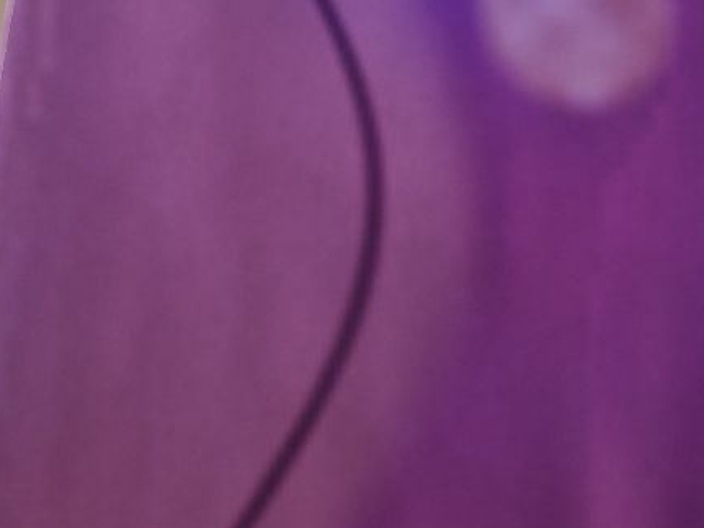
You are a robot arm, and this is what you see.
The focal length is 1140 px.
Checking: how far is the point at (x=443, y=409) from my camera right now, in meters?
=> 0.088 meters
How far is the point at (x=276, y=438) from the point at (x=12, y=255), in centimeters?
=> 2.7 centimeters
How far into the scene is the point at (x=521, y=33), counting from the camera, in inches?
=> 3.9 inches
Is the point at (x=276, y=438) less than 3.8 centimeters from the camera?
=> nope
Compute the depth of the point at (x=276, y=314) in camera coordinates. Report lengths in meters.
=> 0.091 meters
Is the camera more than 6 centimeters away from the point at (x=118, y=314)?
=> yep
